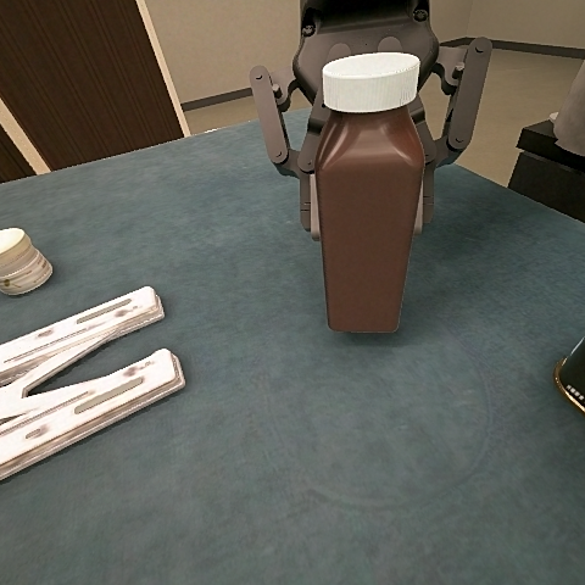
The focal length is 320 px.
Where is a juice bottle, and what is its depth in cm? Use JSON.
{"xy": [349, 187], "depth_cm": 15.0}
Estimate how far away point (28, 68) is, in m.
0.82
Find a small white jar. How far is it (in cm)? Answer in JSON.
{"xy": [37, 268], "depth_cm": 32.8}
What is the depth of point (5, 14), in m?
0.75
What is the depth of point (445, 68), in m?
0.18
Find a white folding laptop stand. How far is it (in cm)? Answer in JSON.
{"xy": [54, 430], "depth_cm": 20.2}
